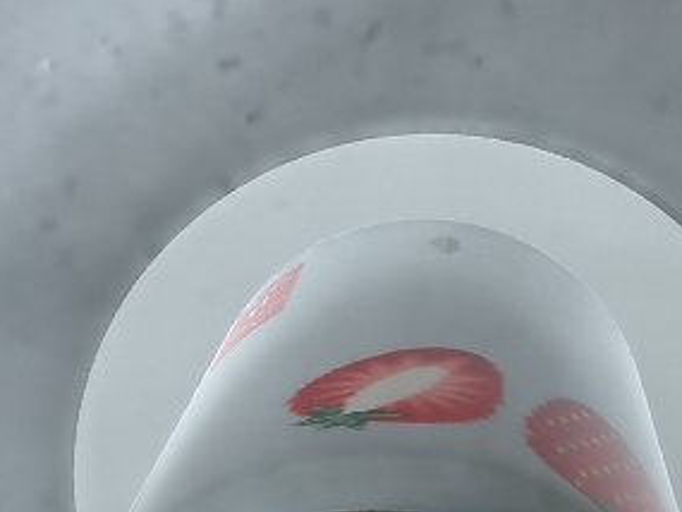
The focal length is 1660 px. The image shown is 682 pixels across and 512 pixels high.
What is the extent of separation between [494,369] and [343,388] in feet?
0.051

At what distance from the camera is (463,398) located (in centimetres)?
14.1

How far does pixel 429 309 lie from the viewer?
0.548ft

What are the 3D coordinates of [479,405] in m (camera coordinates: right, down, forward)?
(0.012, 0.013, 0.140)

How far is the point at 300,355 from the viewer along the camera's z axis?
6.23 inches

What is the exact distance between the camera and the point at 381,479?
125mm

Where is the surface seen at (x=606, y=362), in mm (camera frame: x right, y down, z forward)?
(29, 12, 178)

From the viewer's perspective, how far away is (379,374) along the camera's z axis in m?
0.146

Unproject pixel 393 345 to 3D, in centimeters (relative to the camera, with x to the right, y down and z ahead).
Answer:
(0.5, 0.8, 15.5)

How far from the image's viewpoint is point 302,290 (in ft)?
0.613

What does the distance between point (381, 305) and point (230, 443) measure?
3.4cm

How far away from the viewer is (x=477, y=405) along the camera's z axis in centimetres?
14.0

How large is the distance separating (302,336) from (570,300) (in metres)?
0.041

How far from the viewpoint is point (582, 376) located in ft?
0.536

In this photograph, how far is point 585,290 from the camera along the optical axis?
20.5cm
